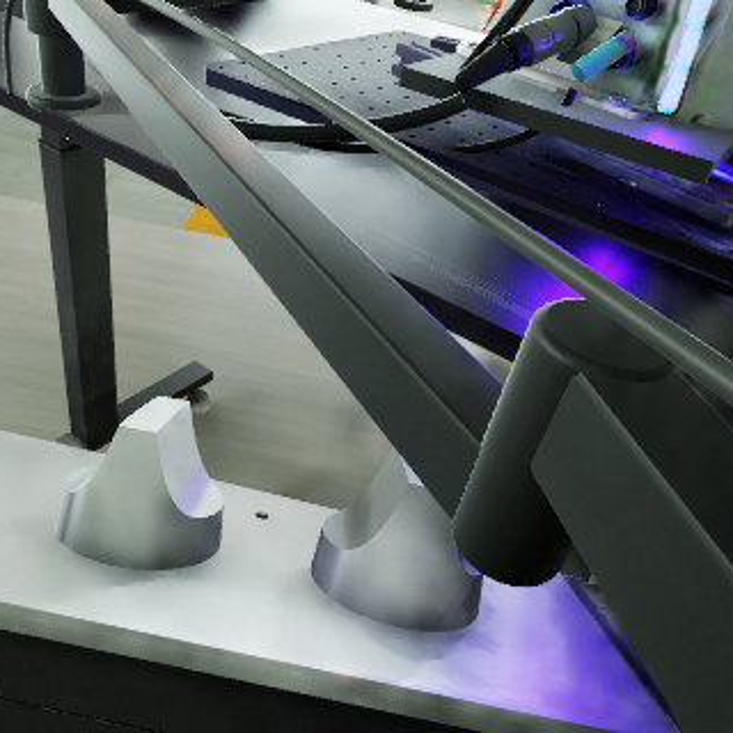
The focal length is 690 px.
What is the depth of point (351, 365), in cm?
16.1
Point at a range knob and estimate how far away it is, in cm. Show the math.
Pixel: (163, 509)
Edges: (139, 410), (139, 570)
Size in pixels = 570 - 410 = 160 px
Actual size ~ 4.3 cm
Depth = focal length * actual size / size in pixels = 690 * 4.3 / 160 = 18.5 cm
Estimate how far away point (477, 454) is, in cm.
12.5
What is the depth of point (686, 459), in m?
0.085
